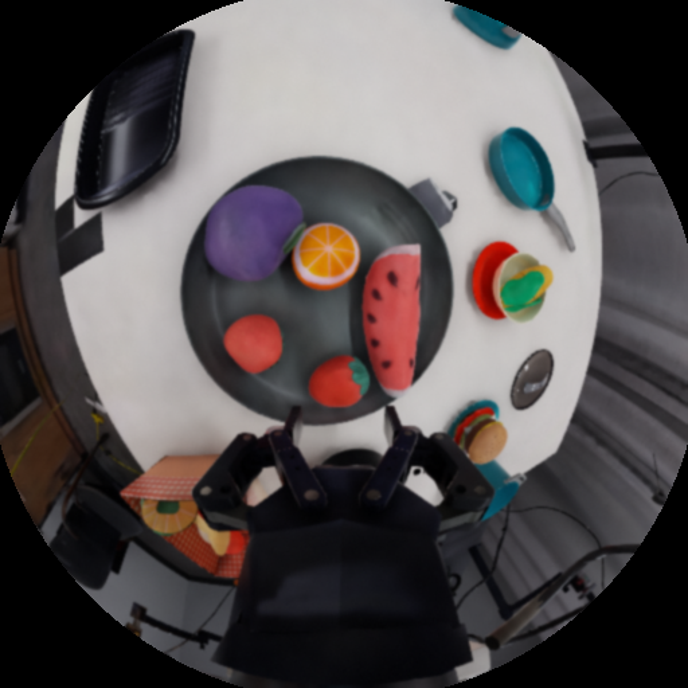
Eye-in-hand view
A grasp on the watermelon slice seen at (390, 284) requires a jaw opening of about 5.1 cm.
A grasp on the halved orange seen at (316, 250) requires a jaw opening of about 5.1 cm.
